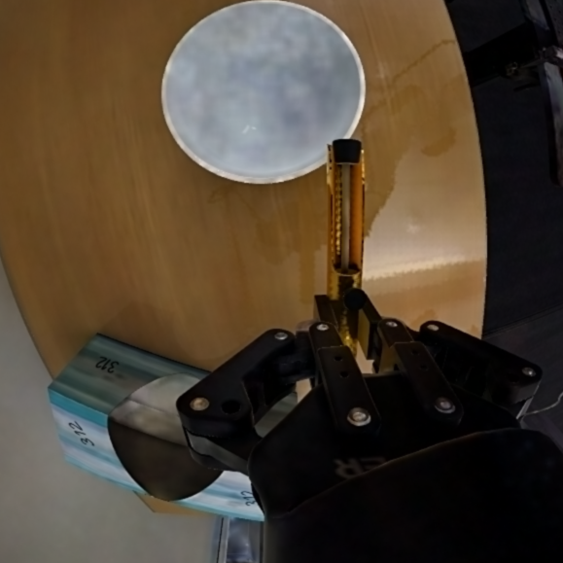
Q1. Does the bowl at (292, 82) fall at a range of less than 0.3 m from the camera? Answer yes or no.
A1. Yes

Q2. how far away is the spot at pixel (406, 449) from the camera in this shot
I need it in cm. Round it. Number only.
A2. 6

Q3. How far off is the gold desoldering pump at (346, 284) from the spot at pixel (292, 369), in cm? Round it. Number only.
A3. 5

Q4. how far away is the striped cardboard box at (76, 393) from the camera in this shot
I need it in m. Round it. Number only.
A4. 0.20

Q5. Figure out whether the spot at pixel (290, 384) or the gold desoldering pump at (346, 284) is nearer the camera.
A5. spot at pixel (290, 384)

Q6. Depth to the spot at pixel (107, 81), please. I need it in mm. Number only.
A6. 202

